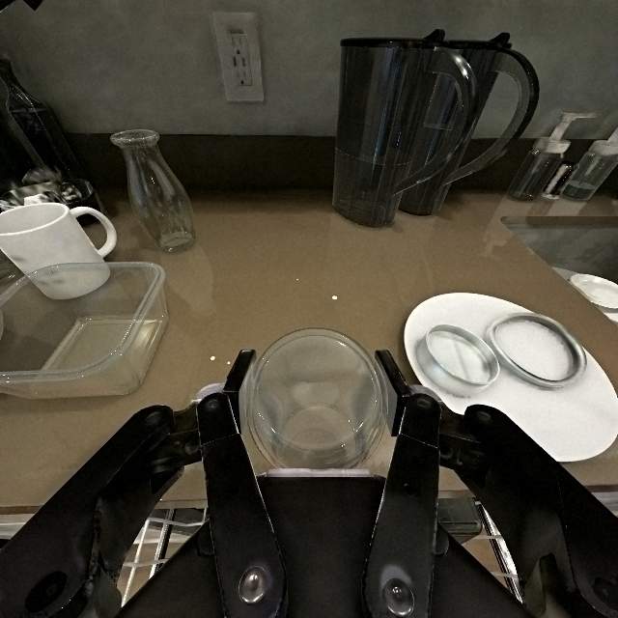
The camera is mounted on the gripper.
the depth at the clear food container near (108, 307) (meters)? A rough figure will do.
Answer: 0.32
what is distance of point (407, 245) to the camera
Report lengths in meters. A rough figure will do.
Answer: 0.46
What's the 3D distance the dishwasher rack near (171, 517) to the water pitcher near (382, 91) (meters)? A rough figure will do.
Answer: 0.72
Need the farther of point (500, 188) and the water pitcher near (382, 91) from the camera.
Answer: point (500, 188)
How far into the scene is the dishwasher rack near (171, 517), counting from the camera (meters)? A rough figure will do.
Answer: 0.42
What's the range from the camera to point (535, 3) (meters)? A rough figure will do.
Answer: 0.44
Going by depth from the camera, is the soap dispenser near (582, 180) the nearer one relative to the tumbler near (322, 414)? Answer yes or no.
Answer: No.
